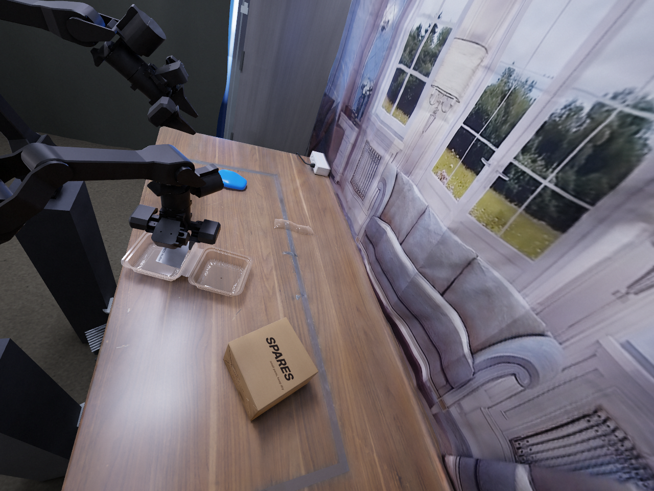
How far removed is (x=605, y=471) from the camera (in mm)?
392

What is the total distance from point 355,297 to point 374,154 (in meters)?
0.506

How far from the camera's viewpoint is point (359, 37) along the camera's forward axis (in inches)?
42.74

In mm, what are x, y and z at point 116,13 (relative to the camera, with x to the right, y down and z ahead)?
(-1269, -1395, 1623)

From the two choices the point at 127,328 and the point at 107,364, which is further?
the point at 127,328

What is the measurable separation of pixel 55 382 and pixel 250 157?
3.215 ft

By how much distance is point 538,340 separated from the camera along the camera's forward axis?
49.9 centimetres

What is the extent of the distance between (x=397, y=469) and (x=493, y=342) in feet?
1.186

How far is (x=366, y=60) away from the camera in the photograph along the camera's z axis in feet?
3.380

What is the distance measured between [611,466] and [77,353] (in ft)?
5.803

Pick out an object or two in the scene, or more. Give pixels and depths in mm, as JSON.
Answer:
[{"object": "clear plastic packet", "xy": [288, 225], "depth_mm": 993}, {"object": "white power outlet box", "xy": [320, 169], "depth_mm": 1299}, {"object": "blue case", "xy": [232, 176], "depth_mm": 1031}, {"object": "brown cardboard packing box", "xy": [251, 361], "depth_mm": 571}]

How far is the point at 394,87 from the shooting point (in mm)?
866

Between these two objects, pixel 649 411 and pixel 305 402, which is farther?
pixel 305 402

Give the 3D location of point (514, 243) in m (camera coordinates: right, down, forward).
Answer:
(0.370, -0.005, 0.531)

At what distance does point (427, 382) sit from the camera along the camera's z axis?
717mm

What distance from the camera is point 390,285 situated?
85.9 cm

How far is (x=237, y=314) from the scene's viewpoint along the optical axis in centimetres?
71.7

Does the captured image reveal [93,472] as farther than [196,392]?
No
